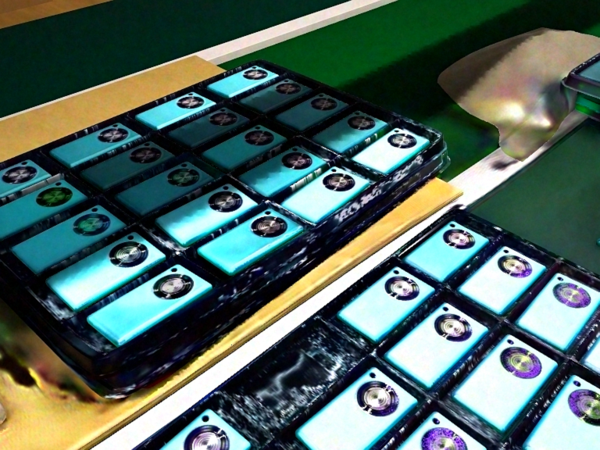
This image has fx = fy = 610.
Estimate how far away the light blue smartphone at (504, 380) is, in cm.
54.1
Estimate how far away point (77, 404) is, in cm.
53.8
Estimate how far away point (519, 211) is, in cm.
80.1
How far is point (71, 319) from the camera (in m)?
0.546
